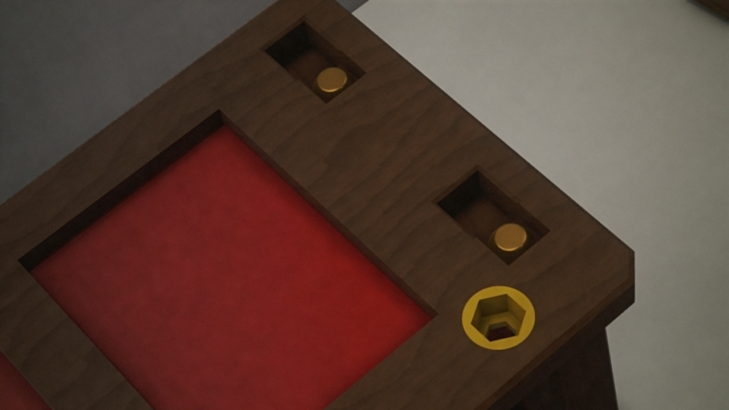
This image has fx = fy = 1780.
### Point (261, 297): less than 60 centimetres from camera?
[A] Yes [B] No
A

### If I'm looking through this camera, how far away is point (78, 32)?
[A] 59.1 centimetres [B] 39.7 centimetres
A

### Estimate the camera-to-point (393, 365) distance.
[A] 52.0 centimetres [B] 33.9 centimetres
B

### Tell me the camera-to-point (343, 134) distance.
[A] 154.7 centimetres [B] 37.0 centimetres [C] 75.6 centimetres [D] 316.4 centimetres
B

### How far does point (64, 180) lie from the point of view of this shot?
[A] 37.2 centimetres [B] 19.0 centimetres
A

